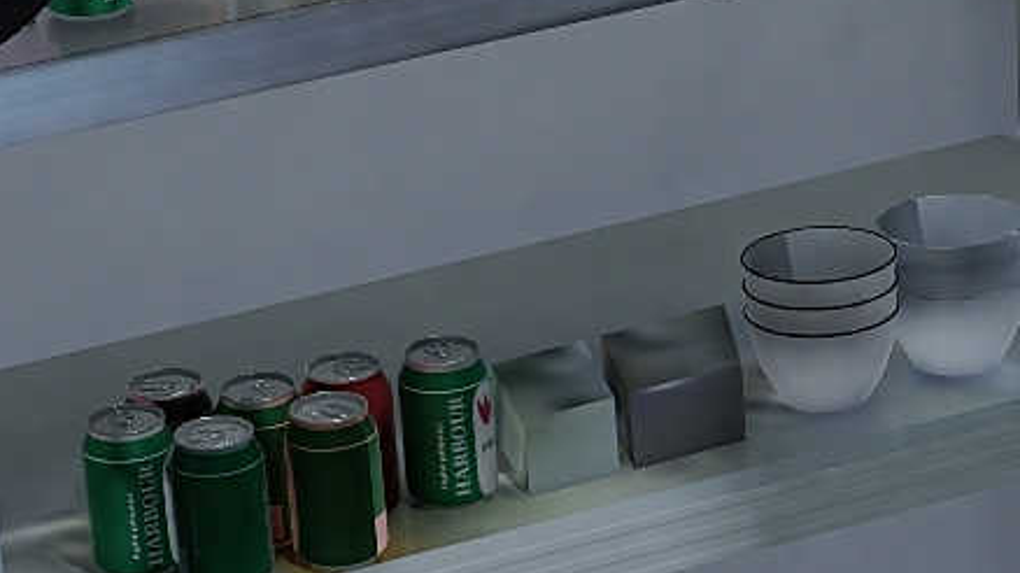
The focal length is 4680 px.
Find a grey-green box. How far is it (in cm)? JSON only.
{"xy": [553, 404], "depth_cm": 335.1}
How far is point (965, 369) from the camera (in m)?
3.481
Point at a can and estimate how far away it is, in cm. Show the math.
Pixel: (338, 462)
Endpoints: (326, 391), (343, 570)
Size in pixels = sqrt((343 - 326)^2 + (570 - 391)^2) = 180 px
Actual size ≈ 12.5 cm
Distance from the camera = focal length * actual size / size in pixels = 4680 * 12.5 / 180 = 325.0 cm
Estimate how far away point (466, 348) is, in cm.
333.3
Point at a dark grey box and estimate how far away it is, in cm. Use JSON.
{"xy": [674, 380], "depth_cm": 337.1}
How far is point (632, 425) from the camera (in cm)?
336.6
